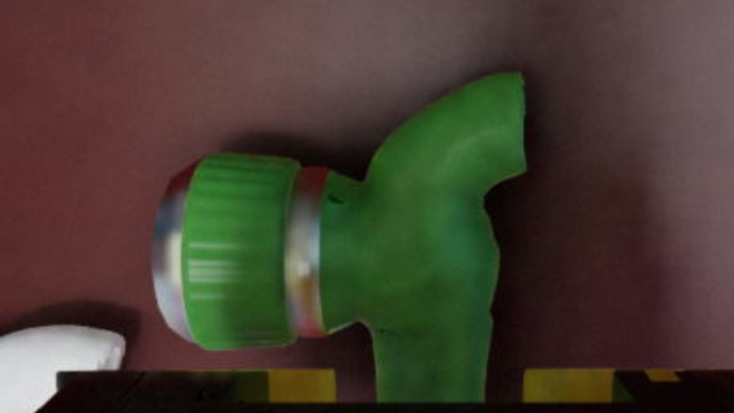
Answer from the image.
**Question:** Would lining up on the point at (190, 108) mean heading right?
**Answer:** No.

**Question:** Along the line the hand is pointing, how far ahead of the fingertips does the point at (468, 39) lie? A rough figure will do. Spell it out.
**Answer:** Three centimetres.

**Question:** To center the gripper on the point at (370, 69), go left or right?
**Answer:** Left.

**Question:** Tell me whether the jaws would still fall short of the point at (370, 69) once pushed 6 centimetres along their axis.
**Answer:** No.

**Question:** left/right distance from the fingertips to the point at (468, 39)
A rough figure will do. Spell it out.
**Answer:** Right one centimetre.

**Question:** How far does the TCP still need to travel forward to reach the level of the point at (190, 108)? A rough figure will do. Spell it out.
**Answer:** Four centimetres.

